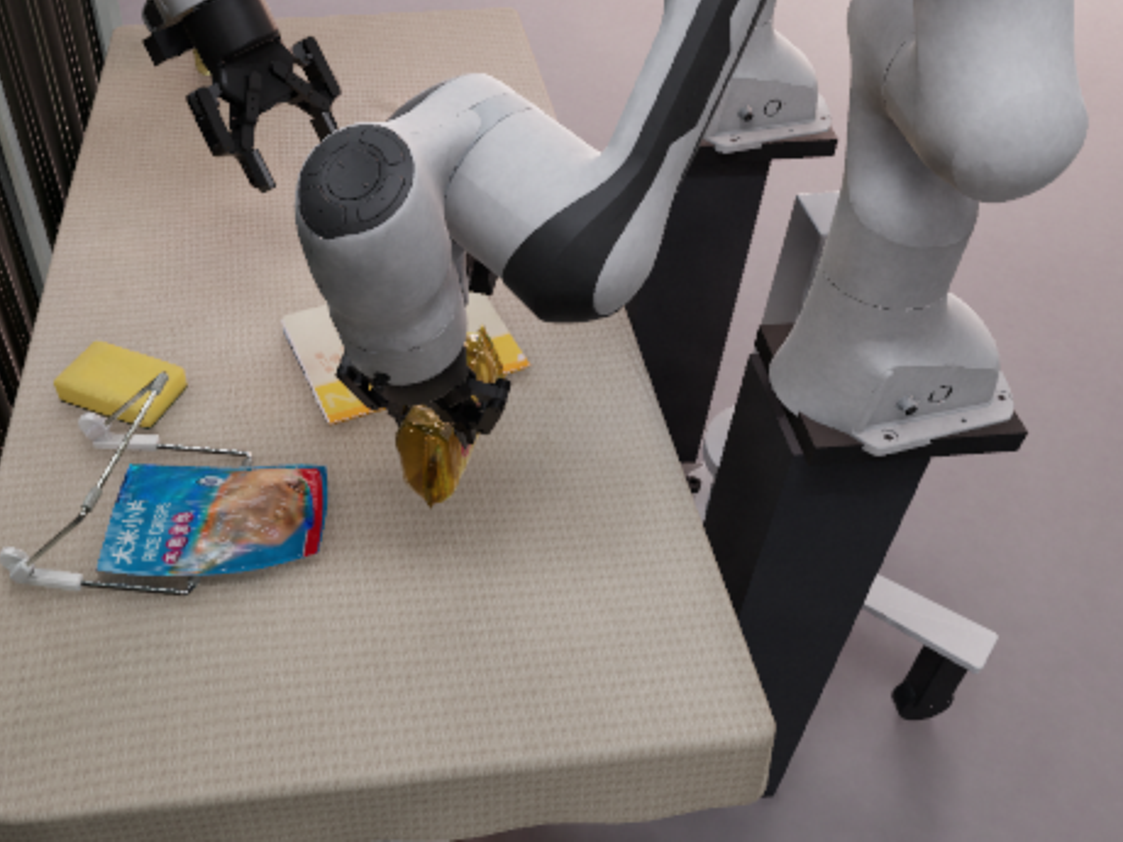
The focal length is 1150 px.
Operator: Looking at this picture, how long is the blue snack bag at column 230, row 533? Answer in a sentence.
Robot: I'd put the blue snack bag at column 230, row 533 at 18.2 centimetres.
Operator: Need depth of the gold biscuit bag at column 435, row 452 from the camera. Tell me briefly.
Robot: Approximately 89.6 centimetres.
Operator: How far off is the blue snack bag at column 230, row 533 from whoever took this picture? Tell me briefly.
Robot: Looks like 96.3 centimetres.
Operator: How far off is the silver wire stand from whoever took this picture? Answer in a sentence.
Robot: The camera is 106.0 centimetres from the silver wire stand.
